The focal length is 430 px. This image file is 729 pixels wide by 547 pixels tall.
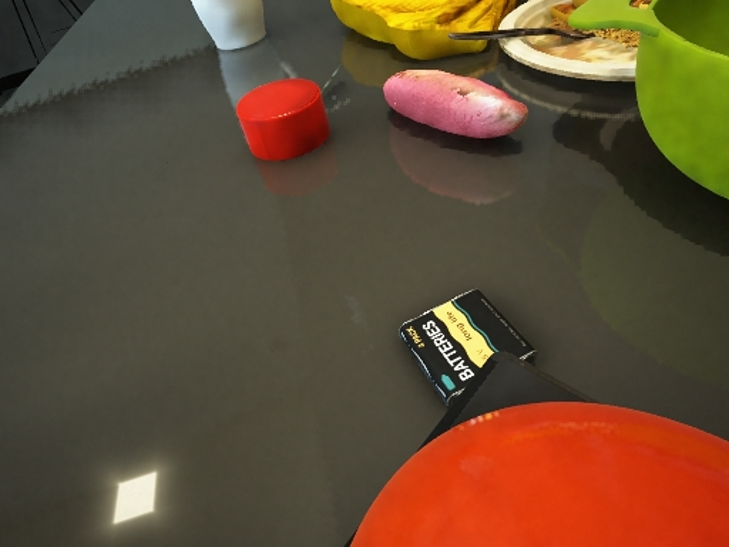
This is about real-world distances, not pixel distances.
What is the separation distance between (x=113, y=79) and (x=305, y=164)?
0.394 m

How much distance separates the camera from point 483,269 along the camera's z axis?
23.0 cm

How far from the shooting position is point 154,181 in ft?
1.162

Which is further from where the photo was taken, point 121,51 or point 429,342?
point 121,51

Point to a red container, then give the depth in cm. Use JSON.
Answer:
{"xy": [285, 120], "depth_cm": 32.0}

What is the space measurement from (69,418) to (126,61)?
567mm

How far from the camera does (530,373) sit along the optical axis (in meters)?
0.105

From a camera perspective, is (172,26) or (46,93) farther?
(172,26)

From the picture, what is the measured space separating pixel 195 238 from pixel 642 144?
0.304 m

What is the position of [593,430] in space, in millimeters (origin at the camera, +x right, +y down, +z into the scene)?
(33, 23, 62)

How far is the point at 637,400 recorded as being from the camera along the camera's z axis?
17.0 cm

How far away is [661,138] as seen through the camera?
0.218 m

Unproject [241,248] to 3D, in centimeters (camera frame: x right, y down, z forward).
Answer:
(-7.9, -1.6, 27.6)

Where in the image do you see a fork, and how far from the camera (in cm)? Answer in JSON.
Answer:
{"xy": [494, 34], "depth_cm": 37.8}

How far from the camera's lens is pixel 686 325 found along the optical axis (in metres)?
0.189

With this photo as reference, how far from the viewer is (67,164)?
1.323 ft

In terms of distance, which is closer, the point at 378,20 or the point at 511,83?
the point at 511,83

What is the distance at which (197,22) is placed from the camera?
685 mm

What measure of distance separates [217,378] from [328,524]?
0.292 ft
